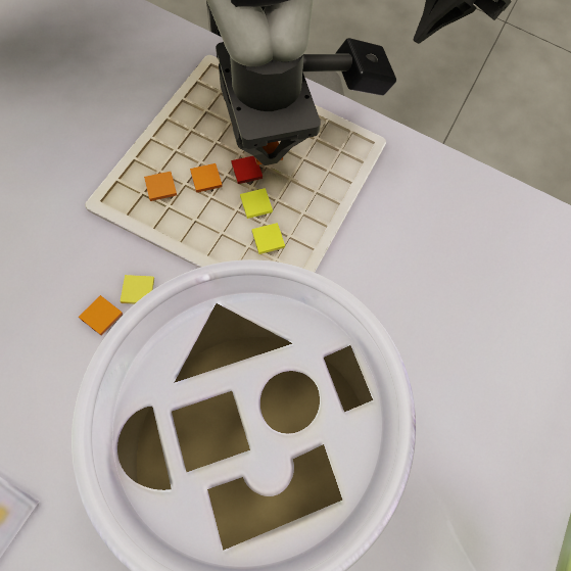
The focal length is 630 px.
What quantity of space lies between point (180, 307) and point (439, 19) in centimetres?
50.9

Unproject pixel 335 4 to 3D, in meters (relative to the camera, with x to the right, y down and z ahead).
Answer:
(0.140, -0.798, 1.709)

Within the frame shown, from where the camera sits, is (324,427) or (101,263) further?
(101,263)

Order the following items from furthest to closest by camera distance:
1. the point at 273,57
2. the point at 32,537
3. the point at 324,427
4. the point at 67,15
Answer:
the point at 67,15 > the point at 32,537 > the point at 273,57 > the point at 324,427

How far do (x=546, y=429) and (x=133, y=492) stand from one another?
1.255 feet

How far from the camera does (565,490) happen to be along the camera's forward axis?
0.54 meters

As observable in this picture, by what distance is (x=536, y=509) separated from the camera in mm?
536

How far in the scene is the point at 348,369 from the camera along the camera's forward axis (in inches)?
18.57

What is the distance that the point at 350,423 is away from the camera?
35.5 centimetres

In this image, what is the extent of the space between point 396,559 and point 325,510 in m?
0.22

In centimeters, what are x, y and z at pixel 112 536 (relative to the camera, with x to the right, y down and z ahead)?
(-7.9, 11.6, 32.1)

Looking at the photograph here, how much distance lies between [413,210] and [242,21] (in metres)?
0.28

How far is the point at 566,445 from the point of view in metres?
0.56

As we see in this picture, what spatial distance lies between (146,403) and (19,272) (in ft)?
0.98

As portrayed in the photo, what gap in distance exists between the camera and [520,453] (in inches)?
21.72

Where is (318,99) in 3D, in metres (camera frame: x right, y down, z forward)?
(0.036, -0.207, 0.682)

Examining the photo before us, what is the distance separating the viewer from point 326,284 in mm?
370

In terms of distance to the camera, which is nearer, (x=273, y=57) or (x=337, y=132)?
(x=273, y=57)

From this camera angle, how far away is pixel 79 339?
1.892 ft

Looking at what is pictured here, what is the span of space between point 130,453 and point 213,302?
14.1cm

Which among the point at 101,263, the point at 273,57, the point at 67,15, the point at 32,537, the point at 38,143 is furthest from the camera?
the point at 67,15

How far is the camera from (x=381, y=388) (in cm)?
36.0

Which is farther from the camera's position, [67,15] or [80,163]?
[67,15]
